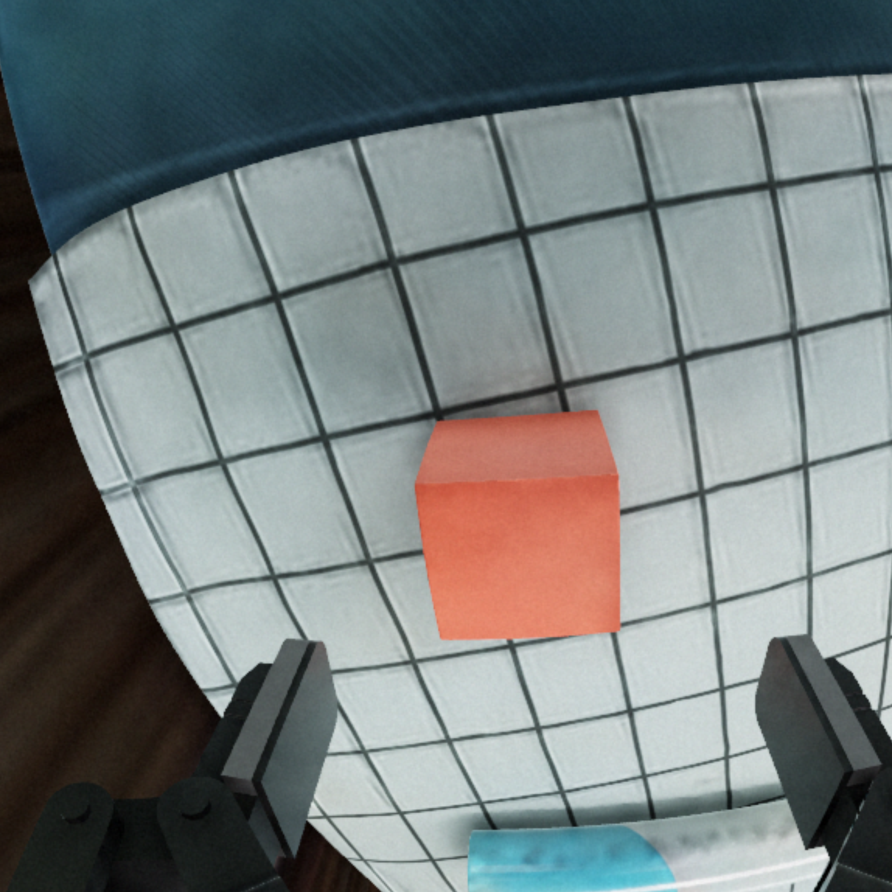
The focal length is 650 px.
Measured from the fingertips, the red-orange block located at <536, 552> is 42 mm away.
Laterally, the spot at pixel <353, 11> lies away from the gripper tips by 55 mm left.
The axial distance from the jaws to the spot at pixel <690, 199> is 89 mm.
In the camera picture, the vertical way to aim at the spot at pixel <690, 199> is up.
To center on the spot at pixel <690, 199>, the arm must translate right.
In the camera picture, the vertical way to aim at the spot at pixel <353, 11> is up.
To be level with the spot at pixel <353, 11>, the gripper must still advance 91 mm.
